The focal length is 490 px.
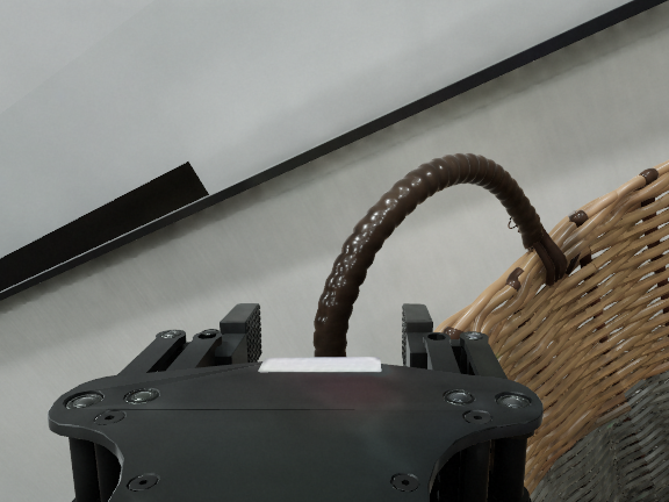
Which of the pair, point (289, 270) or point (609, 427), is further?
point (289, 270)

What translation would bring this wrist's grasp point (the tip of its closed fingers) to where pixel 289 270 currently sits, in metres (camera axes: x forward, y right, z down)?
(0.474, -0.055, -0.002)

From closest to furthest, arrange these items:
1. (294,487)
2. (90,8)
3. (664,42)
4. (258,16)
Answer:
(294,487) → (664,42) → (258,16) → (90,8)

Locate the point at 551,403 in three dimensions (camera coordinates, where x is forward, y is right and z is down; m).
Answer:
(0.250, 0.114, 0.080)

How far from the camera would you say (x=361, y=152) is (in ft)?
1.736

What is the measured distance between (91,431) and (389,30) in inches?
17.58

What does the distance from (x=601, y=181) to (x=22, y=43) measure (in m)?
0.653

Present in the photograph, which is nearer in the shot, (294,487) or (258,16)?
(294,487)

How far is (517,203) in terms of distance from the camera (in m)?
0.205

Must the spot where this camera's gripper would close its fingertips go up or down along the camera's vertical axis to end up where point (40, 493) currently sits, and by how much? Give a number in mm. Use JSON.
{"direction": "down", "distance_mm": 512}

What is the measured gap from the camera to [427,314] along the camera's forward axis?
0.149 m

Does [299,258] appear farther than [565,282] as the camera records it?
Yes

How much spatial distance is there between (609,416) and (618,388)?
0.75 inches

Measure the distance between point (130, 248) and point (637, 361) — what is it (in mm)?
633

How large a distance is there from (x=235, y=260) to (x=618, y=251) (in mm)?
499

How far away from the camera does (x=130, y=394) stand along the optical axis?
97mm

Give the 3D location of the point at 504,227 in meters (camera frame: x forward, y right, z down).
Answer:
(0.515, 0.183, -0.026)

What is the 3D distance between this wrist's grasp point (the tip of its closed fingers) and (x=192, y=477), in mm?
91

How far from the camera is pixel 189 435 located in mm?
83

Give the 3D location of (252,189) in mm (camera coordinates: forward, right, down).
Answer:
(596, -97, -73)

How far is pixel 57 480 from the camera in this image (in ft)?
3.574

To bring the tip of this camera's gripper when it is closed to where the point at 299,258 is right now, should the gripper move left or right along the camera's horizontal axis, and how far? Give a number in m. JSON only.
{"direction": "left", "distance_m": 0.042}

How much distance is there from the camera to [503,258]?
20.92 inches

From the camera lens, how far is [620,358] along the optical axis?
0.265 m

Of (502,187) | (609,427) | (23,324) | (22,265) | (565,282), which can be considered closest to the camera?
(502,187)

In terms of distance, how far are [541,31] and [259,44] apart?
0.269 metres

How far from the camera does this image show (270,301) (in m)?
0.669
